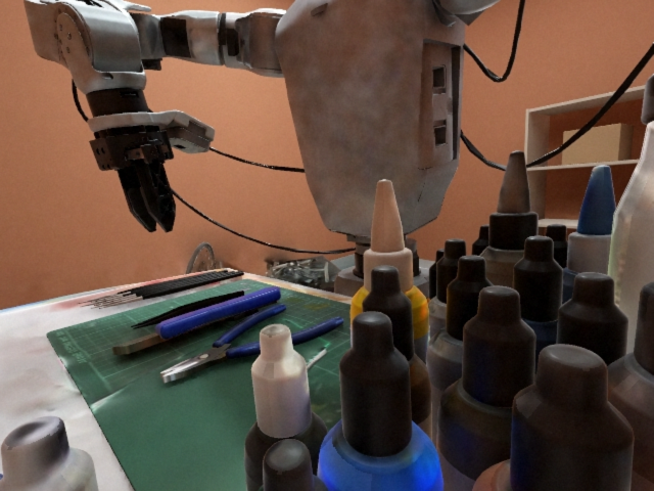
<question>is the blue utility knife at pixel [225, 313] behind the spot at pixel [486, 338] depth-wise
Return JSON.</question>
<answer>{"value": true}</answer>
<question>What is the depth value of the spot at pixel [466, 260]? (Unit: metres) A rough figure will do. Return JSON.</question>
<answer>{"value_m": 0.12}</answer>
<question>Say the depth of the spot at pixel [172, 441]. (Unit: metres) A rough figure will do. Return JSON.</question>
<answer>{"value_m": 0.16}</answer>
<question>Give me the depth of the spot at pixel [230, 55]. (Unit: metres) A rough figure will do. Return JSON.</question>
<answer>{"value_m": 0.45}</answer>
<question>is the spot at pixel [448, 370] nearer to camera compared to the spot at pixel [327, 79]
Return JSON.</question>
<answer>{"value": true}</answer>
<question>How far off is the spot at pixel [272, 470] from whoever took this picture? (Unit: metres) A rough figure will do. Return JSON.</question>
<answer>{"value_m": 0.06}</answer>
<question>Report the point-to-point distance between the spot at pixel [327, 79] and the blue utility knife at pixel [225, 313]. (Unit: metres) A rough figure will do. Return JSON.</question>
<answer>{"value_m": 0.26}</answer>
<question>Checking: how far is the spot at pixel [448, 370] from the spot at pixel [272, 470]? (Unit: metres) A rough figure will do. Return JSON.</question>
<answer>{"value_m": 0.08}</answer>
